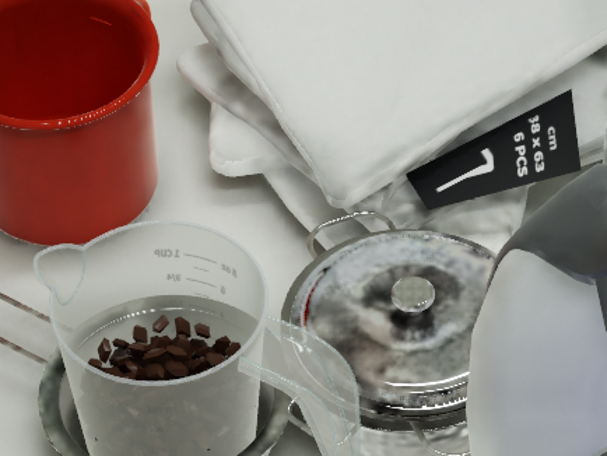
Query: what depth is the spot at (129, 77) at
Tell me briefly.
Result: 115.5cm, roughly.
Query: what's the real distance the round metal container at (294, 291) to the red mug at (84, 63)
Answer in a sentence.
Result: It's about 16.9cm.
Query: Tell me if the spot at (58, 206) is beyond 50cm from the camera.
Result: Yes
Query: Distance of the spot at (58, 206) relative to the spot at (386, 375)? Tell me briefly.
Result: roughly 17.9cm
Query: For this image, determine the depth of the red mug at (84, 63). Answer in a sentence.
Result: I'd say 116.5cm.
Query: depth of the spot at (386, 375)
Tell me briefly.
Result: Around 102.0cm.
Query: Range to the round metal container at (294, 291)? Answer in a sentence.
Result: It's 106.2cm away.
